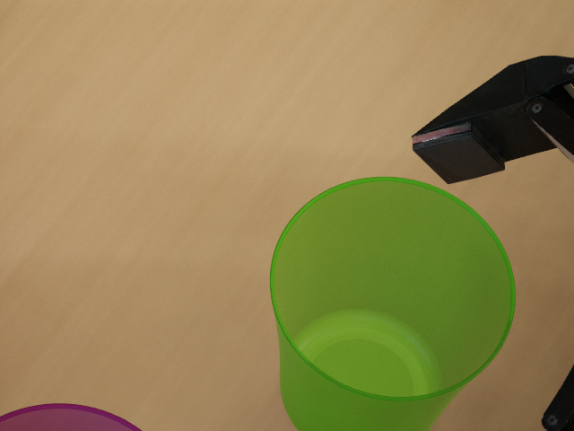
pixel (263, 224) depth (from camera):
79 centimeters
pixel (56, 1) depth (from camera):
83 centimeters
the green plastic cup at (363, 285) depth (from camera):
76 centimeters
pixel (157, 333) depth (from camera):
77 centimeters
